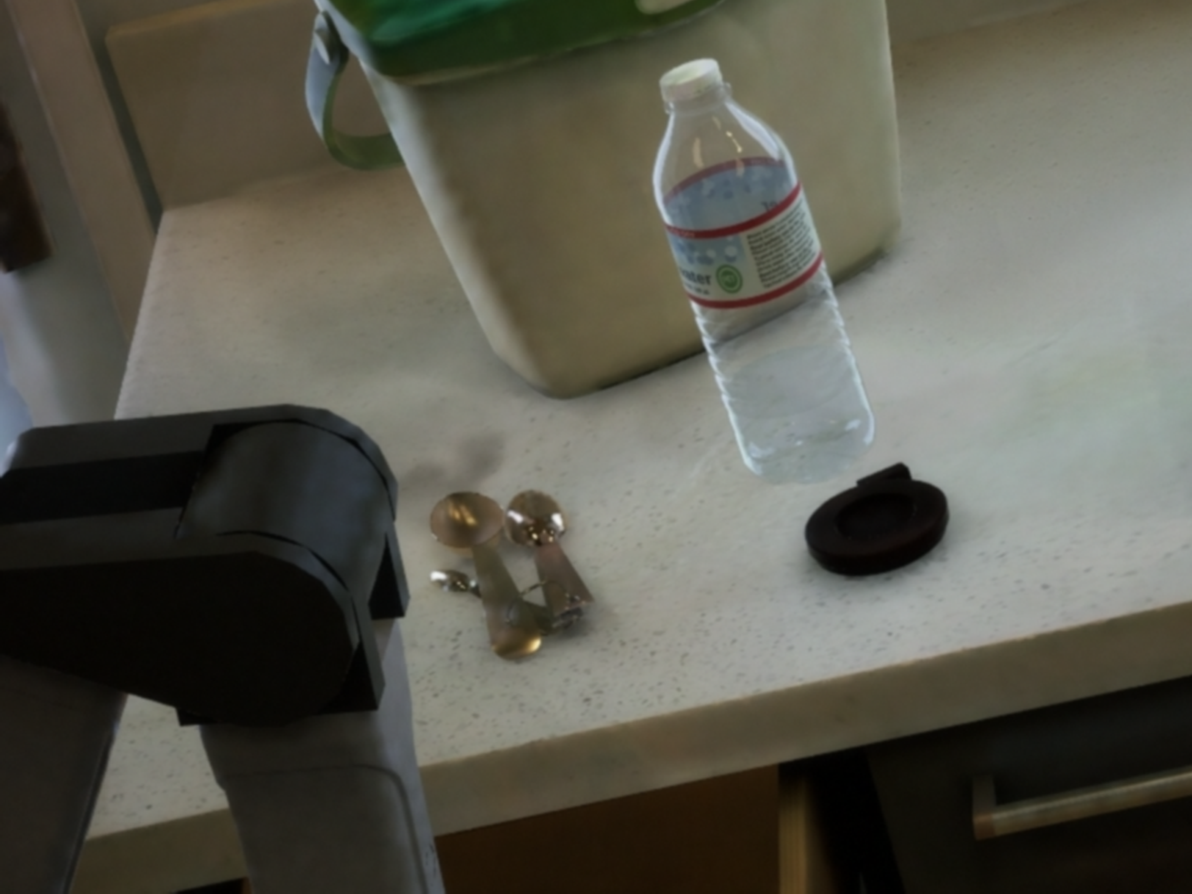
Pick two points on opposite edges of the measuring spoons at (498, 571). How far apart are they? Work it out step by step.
True span ≈ 5.7 cm
Endpoints: (442, 590), (563, 551)
Span in pixels = √((563 − 442)² + (590 − 551)²) = 127 px
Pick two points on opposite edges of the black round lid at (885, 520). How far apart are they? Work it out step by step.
True span ≈ 6.4 cm
Endpoints: (818, 565), (938, 487)
Span in pixels = √((938 − 818)² + (565 − 487)²) = 143 px
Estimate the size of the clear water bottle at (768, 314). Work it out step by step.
True span ≈ 18.8 cm
Endpoints: (696, 97), (825, 482)
Span in pixels = √((825 − 696)² + (482 − 97)²) = 406 px
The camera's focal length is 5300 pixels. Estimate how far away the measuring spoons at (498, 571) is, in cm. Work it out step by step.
Depth = focal length × true span ÷ span in pixels = 5300 × 5.7 ÷ 127 = 237.9 cm
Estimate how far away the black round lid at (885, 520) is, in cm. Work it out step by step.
Depth = focal length × true span ÷ span in pixels = 5300 × 6.4 ÷ 143 = 237.2 cm
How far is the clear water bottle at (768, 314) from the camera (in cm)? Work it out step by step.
Depth = focal length × true span ÷ span in pixels = 5300 × 18.8 ÷ 406 = 245.4 cm
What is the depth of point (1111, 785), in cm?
223.0
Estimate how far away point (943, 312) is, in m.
2.491
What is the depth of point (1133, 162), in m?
2.582
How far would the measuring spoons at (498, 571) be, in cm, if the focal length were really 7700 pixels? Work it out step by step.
Depth = focal length × true span ÷ span in pixels = 7700 × 5.7 ÷ 127 = 345.6 cm
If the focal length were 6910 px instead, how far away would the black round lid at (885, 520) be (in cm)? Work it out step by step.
Depth = focal length × true span ÷ span in pixels = 6910 × 6.4 ÷ 143 = 309.3 cm
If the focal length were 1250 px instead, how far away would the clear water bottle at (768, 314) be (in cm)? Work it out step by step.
Depth = focal length × true span ÷ span in pixels = 1250 × 18.8 ÷ 406 = 57.9 cm
